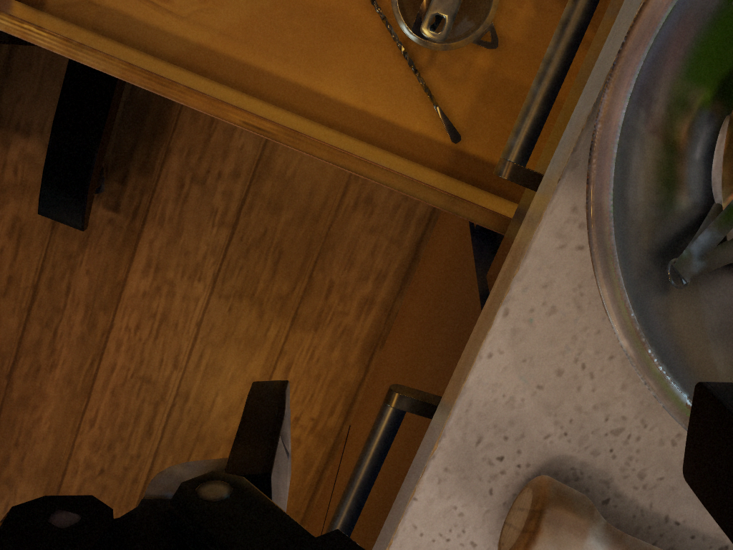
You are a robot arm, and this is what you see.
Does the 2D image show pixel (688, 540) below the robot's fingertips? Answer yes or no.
yes

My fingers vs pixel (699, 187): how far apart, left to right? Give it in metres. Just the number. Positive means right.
0.104

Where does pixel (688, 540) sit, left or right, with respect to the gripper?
right

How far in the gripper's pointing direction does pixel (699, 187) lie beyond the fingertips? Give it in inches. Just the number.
5.4

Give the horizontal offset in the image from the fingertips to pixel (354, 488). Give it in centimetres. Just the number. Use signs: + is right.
-2.2

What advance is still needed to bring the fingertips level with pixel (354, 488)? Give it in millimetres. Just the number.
221

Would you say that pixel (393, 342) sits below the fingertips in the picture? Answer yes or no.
no

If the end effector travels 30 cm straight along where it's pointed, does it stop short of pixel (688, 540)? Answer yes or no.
no

